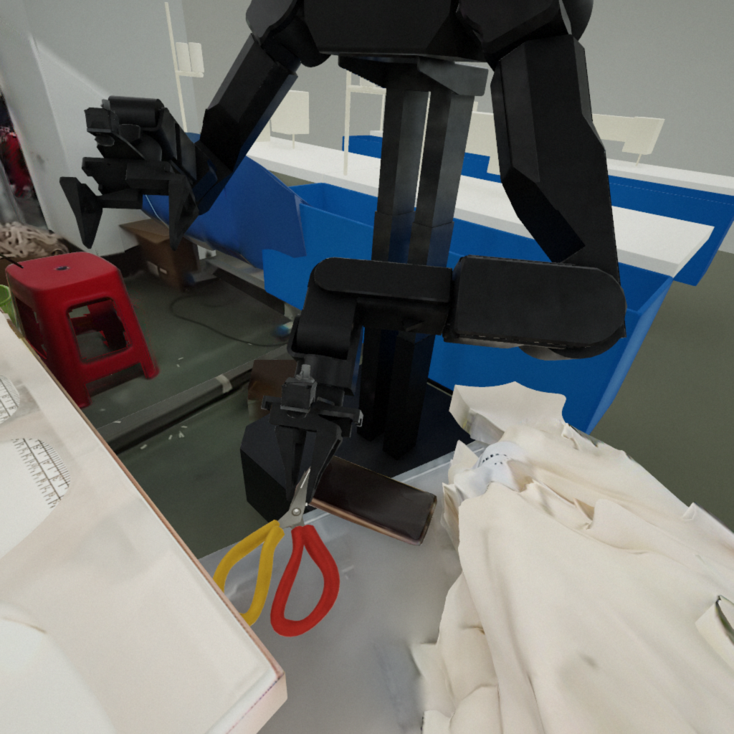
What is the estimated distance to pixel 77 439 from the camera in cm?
39.0

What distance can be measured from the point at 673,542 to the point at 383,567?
0.257 m

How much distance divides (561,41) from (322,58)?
0.438 m

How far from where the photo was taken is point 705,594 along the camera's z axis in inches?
11.64

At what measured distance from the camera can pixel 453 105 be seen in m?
0.670

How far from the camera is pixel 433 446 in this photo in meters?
1.145

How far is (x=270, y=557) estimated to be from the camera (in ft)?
1.244

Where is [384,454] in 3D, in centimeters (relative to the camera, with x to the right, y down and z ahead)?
(4.6, 22.9, 111.0)

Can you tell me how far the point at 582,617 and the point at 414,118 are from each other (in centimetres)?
77.4

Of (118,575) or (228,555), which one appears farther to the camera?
(228,555)

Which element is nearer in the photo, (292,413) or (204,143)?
(292,413)

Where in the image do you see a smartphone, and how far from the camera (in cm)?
(361, 505), 47.2 cm

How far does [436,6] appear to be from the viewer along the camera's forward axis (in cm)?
50.4

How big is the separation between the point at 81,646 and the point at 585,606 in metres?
0.323

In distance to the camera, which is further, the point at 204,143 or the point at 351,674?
the point at 204,143

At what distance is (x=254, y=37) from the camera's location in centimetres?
70.0

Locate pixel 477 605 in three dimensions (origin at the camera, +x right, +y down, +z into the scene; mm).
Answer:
(81, 175, 310)

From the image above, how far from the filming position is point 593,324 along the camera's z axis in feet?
1.367

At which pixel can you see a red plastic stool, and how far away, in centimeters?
(66, 281), 141.5 centimeters
